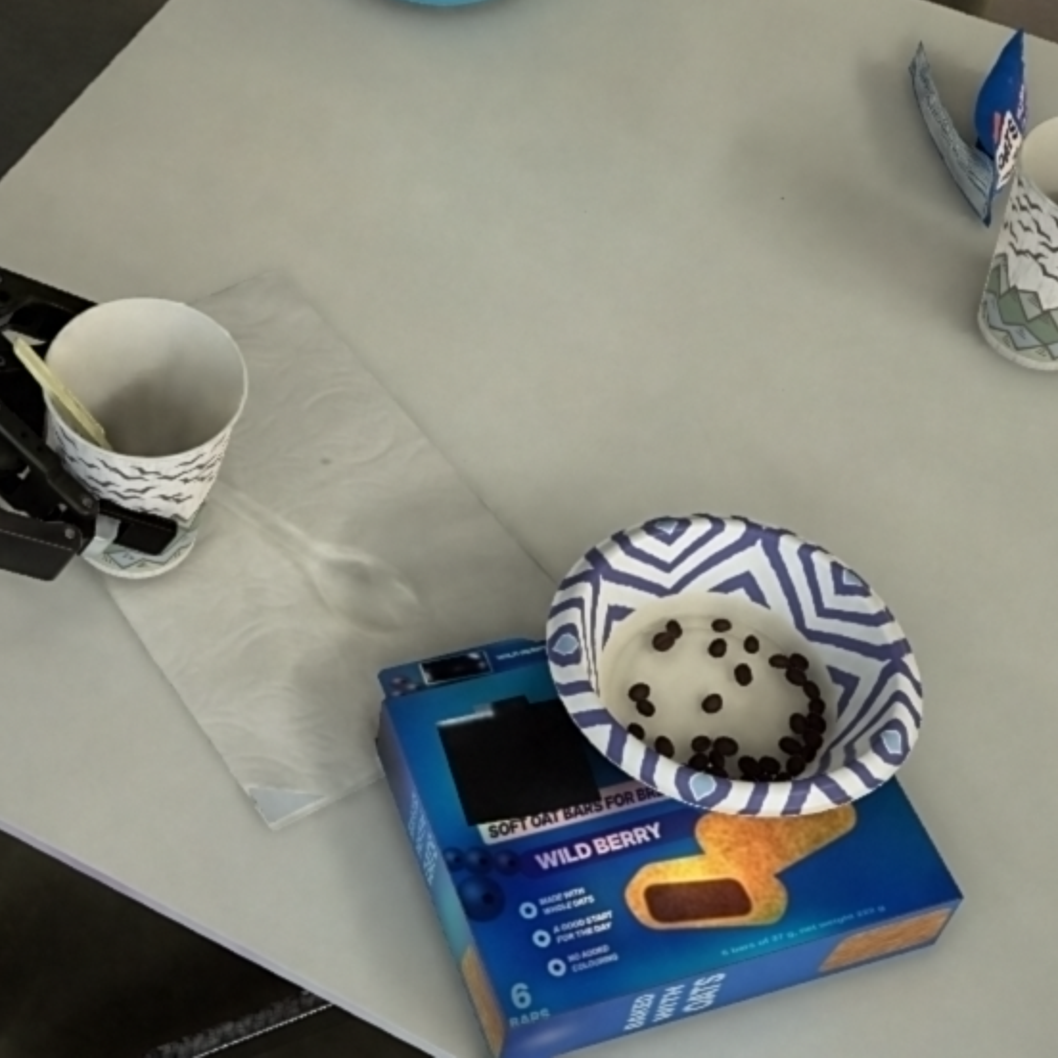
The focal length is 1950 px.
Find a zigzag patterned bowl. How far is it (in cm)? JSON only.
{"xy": [802, 606], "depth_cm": 83.8}
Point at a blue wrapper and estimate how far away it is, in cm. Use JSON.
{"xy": [997, 104], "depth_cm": 110.0}
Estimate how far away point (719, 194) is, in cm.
110.5
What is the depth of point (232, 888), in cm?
80.5
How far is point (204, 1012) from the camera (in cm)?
153.2
